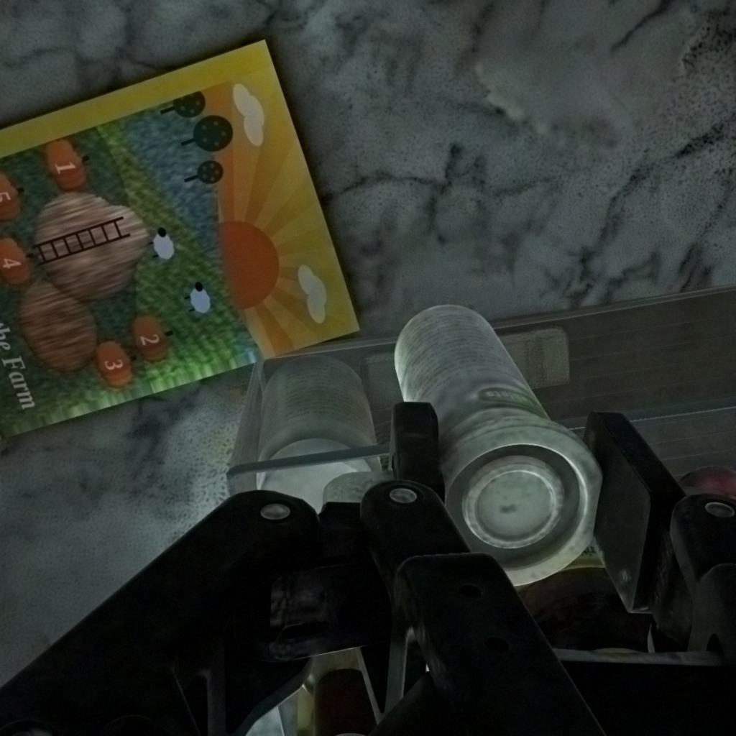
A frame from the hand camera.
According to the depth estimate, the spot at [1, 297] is 38.5 cm from the camera.
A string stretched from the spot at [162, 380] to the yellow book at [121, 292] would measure 4.4 cm.
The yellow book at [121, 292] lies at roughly 38.5 cm from the camera.
